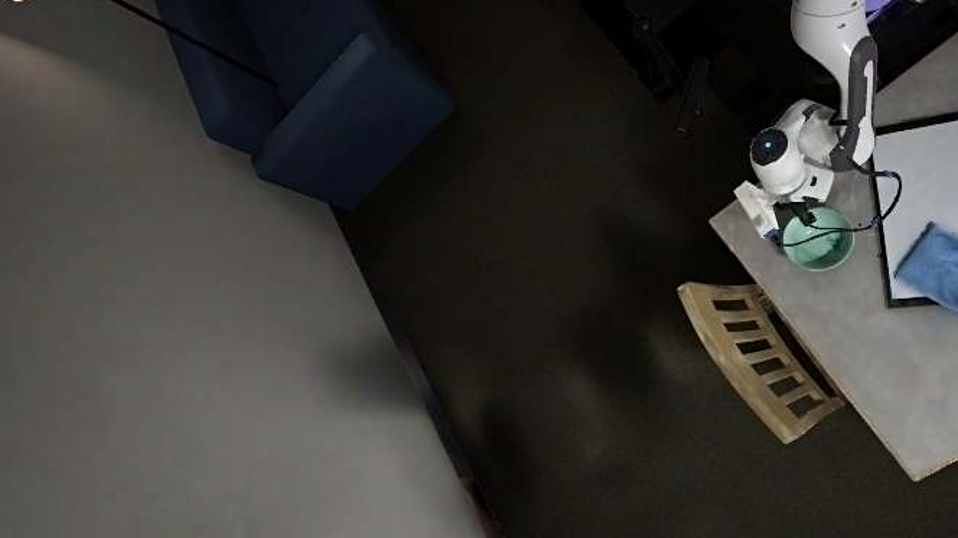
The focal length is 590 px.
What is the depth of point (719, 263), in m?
2.277
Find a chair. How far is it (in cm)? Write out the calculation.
Position in the image: (710, 335)
Endpoints: (703, 282), (814, 423)
Span in pixels = √((814 − 703)² + (423 − 282)²) = 179 px
Actual span ≈ 42.1 cm
Distance = focal length × actual span / span in pixels = 590 × 42.1 / 179 = 138.8 cm
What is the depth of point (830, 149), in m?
1.088
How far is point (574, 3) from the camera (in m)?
2.780
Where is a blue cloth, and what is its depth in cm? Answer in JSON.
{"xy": [944, 279], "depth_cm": 126.8}
